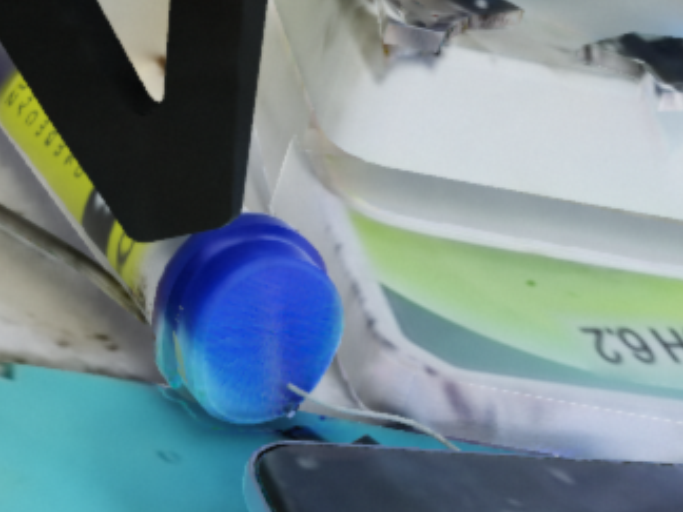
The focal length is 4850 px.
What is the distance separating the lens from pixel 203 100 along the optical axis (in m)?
0.553

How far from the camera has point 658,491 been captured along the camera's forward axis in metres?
0.664

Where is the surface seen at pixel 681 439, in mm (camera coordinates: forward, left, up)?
(701, -49, -27)

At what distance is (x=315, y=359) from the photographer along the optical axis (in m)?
0.675

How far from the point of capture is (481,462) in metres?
0.659

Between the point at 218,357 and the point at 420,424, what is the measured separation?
1.17 inches

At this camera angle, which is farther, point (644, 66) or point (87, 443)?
point (644, 66)

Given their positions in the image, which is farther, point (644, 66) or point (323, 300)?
point (644, 66)

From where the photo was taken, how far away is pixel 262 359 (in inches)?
26.42

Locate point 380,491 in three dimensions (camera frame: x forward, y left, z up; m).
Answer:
(0.646, -0.005, -0.031)

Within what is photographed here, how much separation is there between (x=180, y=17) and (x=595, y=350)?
0.562 ft

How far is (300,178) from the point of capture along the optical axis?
73.2 cm

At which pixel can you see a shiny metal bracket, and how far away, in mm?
(464, 7), 716 mm

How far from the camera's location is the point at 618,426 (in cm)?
69.8

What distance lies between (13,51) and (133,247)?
12.4cm

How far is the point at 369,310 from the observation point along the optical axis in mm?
699

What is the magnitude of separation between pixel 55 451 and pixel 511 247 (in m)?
0.100
